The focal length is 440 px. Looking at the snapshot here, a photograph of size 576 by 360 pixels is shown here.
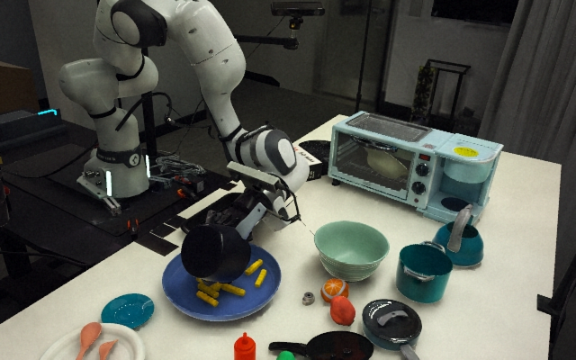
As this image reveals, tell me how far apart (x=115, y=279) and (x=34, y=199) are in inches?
21.41

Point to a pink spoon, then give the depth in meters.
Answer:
(88, 334), 0.798 meters

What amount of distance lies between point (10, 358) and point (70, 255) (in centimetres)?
35.4

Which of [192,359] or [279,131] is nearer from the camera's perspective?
[192,359]

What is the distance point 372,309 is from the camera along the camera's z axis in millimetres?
876

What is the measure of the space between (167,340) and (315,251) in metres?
0.415

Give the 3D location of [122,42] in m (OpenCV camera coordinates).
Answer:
(-0.381, -0.317, 1.017)

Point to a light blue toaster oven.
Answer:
[418, 181]

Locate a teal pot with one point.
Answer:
[426, 277]

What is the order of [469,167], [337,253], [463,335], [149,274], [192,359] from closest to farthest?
[192,359], [463,335], [149,274], [337,253], [469,167]

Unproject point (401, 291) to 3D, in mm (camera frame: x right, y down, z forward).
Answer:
(246, 240, 951)

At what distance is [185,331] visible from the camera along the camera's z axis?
840 mm

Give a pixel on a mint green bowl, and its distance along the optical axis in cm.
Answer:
[365,249], 104.4 cm

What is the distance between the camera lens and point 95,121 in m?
1.195

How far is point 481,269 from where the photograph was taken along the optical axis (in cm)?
105.6

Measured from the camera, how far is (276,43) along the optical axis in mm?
1444

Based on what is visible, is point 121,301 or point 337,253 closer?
point 121,301

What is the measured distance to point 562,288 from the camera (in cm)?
91.0

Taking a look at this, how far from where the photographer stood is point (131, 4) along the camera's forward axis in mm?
858

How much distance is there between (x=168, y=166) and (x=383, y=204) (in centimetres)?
73.9

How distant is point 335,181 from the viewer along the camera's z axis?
140.0 centimetres

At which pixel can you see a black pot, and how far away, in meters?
(207, 252), 0.819 meters
